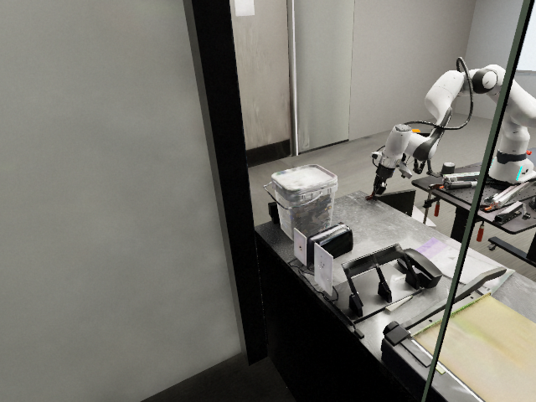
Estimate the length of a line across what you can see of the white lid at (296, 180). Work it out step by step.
Physical size ≈ 22.7 cm
Endpoints: (277, 185), (331, 172)
Size in the image = √((331 - 277)² + (185 - 172)²) = 56 px
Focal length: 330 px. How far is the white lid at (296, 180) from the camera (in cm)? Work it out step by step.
Depth = focal length · physical size / size in the image = 330 · 22.7 / 56 = 133.8 cm
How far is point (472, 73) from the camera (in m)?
1.42
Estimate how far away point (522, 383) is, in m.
0.71
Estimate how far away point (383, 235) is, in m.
1.31
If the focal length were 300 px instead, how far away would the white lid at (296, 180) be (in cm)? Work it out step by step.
Depth = focal length · physical size / size in the image = 300 · 22.7 / 56 = 121.6 cm
